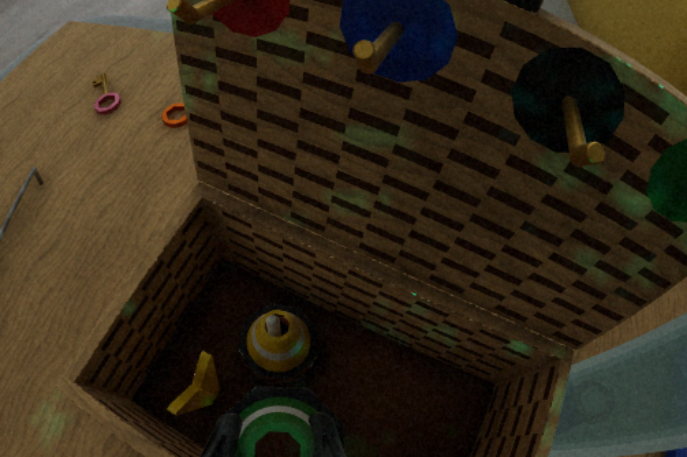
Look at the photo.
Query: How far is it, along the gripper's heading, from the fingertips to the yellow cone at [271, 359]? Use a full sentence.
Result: The remaining forward travel before the fingers are even with the yellow cone at [271, 359] is 2.4 inches.
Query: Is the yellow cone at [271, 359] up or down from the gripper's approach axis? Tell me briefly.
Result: It's down in the gripper's frame.
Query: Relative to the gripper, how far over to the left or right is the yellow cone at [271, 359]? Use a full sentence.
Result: The side offset from the fingertips to the yellow cone at [271, 359] works out to 0.2 inches left.
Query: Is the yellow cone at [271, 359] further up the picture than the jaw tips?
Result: Yes.
